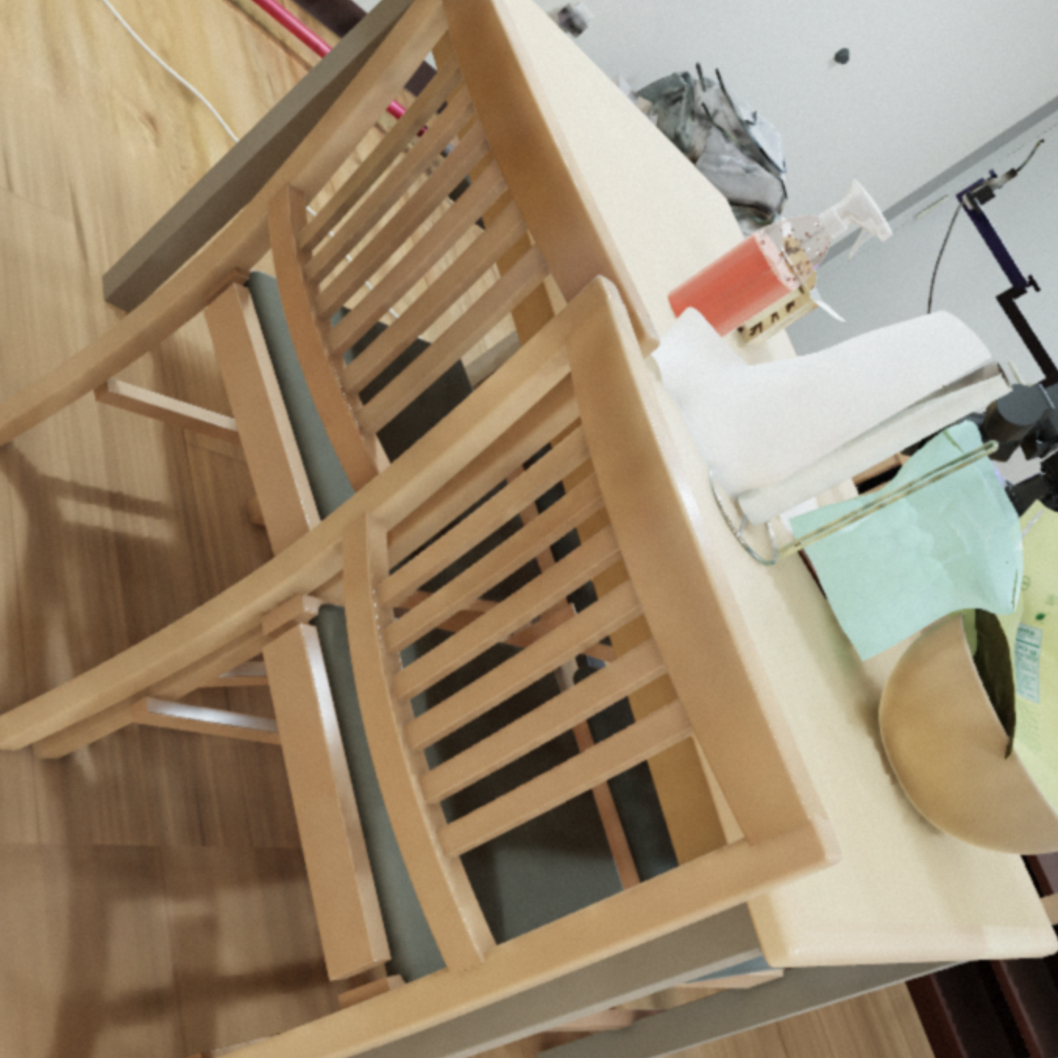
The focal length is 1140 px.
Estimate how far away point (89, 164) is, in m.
1.917
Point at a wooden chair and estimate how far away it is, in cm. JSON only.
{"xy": [378, 384], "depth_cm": 141.3}
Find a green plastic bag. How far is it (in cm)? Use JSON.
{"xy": [871, 570], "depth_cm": 122.1}
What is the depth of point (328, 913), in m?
1.015
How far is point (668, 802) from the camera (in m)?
0.978
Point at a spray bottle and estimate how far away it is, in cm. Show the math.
Position in the image: (796, 242)
Edges: (733, 247), (772, 305)
Apparent span = √((772 - 733)² + (305 - 247)²) = 70 px
Real span ≈ 8.3 cm
Depth = focal length × real span / apparent span = 1140 × 8.3 / 70 = 135.2 cm
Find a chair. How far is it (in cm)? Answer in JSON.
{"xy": [398, 854], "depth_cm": 103.8}
